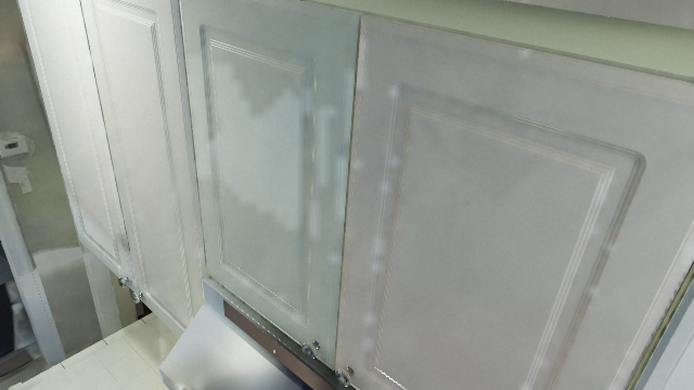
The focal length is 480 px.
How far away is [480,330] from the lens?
57.9 centimetres

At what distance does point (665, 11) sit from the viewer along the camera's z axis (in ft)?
1.991

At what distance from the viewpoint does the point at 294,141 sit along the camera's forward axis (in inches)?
27.17

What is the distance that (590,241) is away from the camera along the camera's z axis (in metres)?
0.456

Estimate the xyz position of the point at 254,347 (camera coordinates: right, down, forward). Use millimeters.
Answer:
(-188, 308, 966)

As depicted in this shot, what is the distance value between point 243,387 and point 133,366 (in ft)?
3.425

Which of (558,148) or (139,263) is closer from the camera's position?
(558,148)

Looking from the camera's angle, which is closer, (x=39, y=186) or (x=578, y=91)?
(x=578, y=91)

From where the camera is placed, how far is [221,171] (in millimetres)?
852

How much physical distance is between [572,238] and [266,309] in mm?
612

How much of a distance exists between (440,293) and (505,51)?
302 millimetres

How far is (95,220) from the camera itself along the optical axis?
1.414 meters

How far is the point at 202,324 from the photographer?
3.375 ft

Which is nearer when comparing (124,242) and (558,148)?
(558,148)

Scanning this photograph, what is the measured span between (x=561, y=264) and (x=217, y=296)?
0.741 m

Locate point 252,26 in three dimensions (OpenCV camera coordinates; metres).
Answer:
(-0.133, -0.235, 0.666)

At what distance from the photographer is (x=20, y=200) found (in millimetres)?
2358
